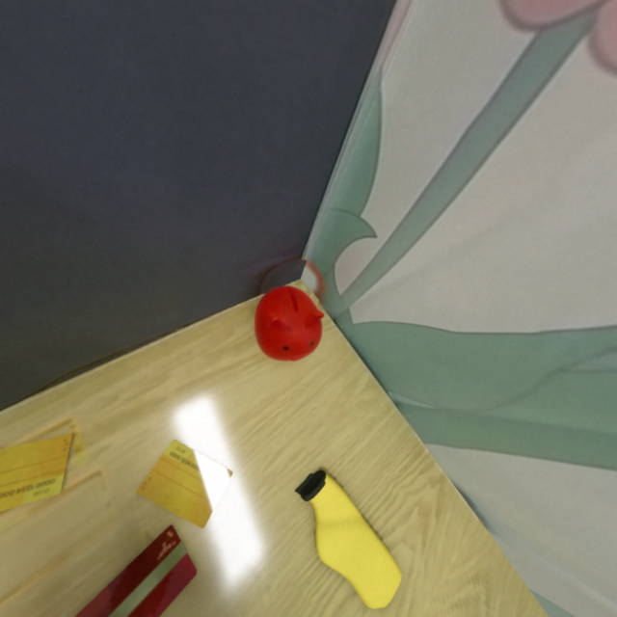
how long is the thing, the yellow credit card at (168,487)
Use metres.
0.086
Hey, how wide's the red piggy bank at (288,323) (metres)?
0.096
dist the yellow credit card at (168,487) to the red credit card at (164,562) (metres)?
0.063
